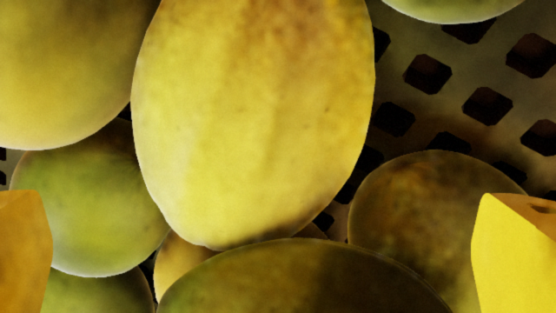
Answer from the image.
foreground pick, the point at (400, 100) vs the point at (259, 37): the point at (259, 37)
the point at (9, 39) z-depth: 4.9 inches
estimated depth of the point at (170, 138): 4.9 inches
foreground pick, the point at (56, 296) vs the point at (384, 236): the point at (384, 236)
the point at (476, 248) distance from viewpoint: 4.0 inches
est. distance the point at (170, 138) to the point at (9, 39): 1.6 inches
